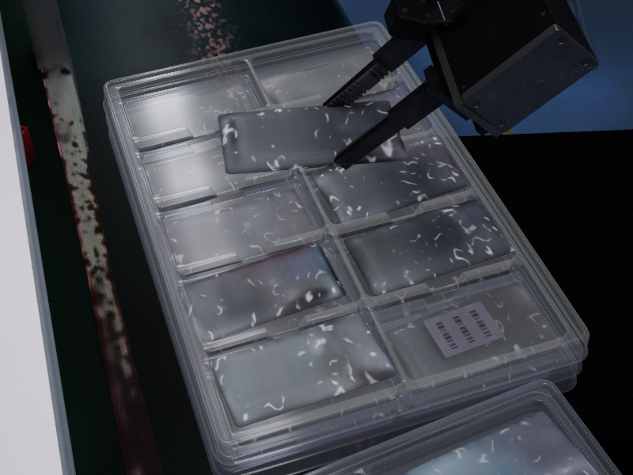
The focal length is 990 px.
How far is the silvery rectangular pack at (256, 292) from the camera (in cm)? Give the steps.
Physical size ≈ 11.9 cm
Edge pixels: (193, 314), (332, 268)
Size in pixels = √((332 - 193)² + (314 - 268)²) = 146 px
Distance from the camera = focal length × physical size / size in pixels = 990 × 11.9 / 146 = 80.7 cm
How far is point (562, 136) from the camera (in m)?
1.47
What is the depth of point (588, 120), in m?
1.98
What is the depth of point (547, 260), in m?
1.31
